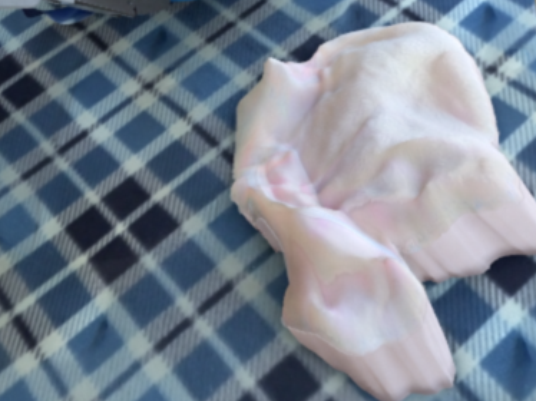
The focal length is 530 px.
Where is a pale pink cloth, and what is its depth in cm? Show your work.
Position in the image: (422, 185)
Edges: (283, 257), (505, 156)
Apparent size = sqrt((505 - 283)^2 + (257 - 156)^2) = 244 px
Actual size ≈ 23.6 cm
Depth = focal length * actual size / apparent size = 530 * 23.6 / 244 = 51.3 cm
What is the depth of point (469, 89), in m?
0.585
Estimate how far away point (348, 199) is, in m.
0.519
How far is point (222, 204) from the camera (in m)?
0.607
